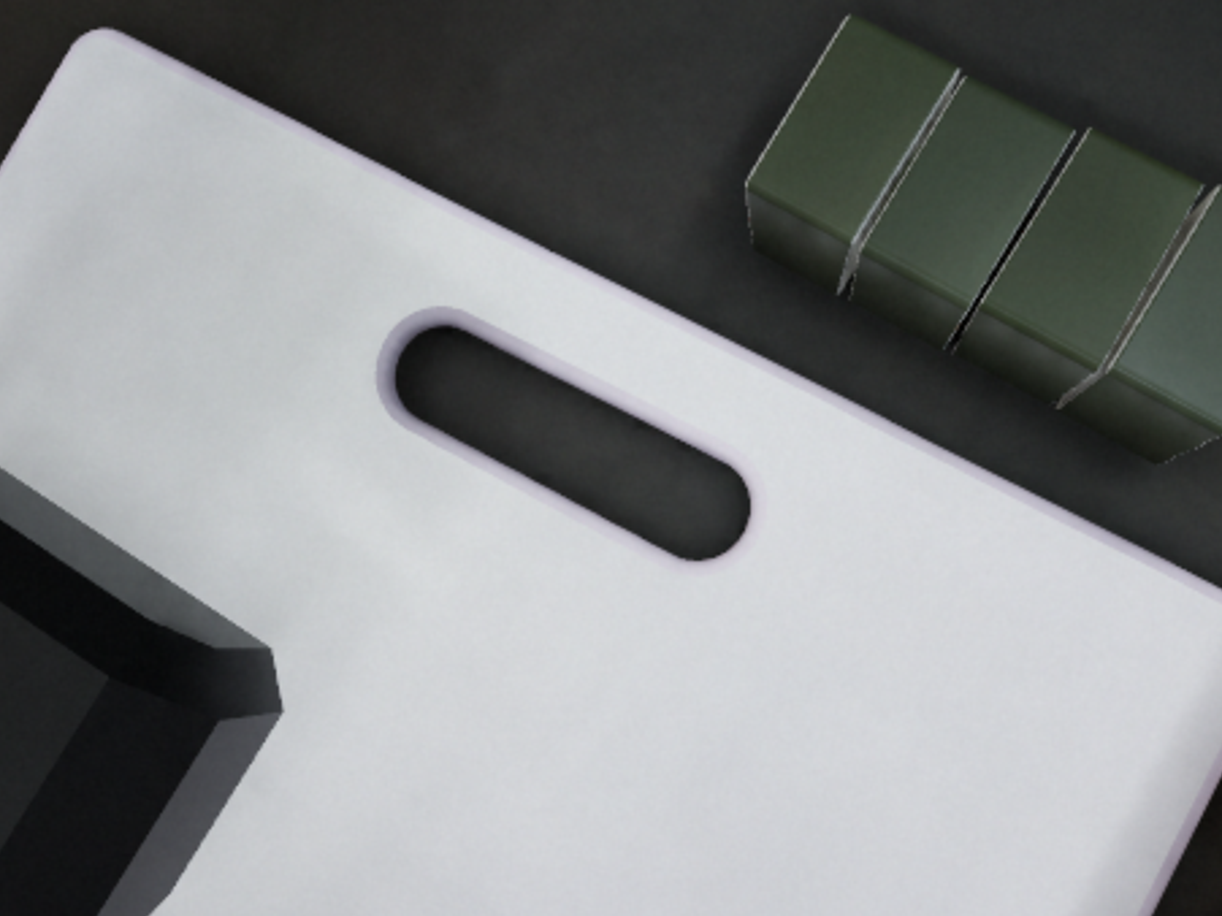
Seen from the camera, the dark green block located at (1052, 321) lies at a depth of 20 centimeters.
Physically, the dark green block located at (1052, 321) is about 5 centimeters in length.
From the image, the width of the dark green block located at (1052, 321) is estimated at 2 centimeters.
